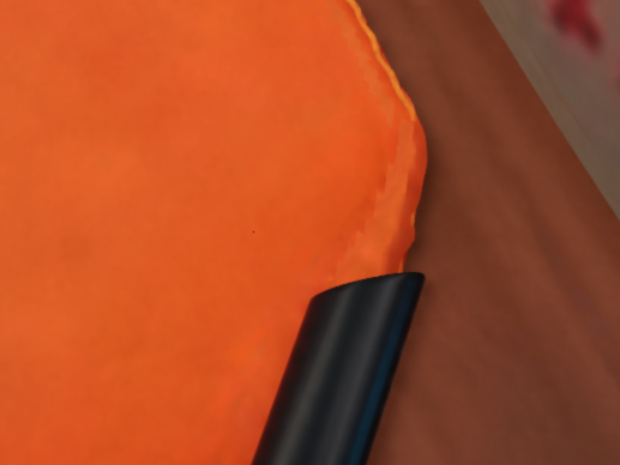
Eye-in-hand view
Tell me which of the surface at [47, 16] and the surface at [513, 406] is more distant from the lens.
The surface at [47, 16] is further away.
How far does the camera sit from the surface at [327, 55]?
It's roughly 0.197 m from the lens.
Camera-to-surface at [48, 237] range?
0.188 m, roughly.
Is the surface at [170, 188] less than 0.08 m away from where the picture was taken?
No.
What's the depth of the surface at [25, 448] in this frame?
0.174 m, roughly.
